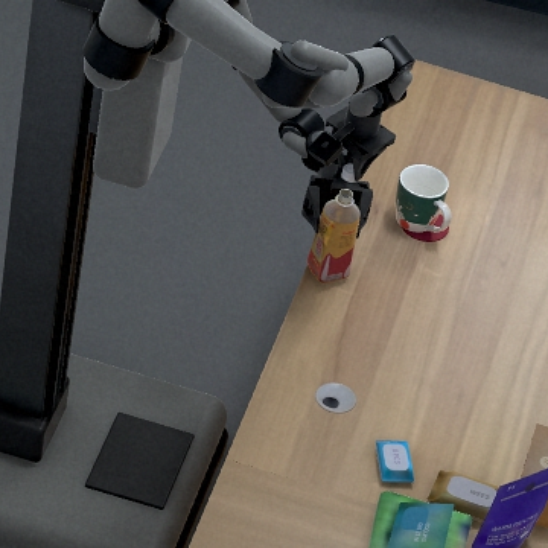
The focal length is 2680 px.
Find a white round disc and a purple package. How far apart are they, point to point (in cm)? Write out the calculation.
White round disc: pixel (324, 396), depth ≈ 435.7 cm
Purple package: pixel (503, 525), depth ≈ 411.8 cm
Gap in the image plane ≈ 34.2 cm
Depth gap = 435.7 − 411.8 = 23.9 cm
Distance = √(gap in the image plane² + depth gap²) = √(34.2² + 23.9²) = 41.7 cm
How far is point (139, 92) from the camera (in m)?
4.229
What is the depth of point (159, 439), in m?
4.928
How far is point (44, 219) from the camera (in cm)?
449.2
